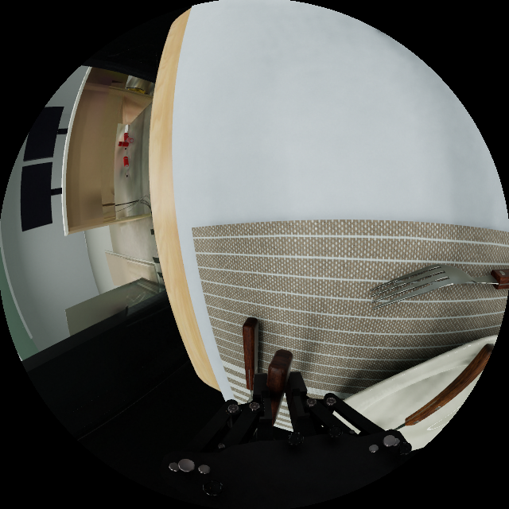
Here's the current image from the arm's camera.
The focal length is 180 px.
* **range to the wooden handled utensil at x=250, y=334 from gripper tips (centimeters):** 4
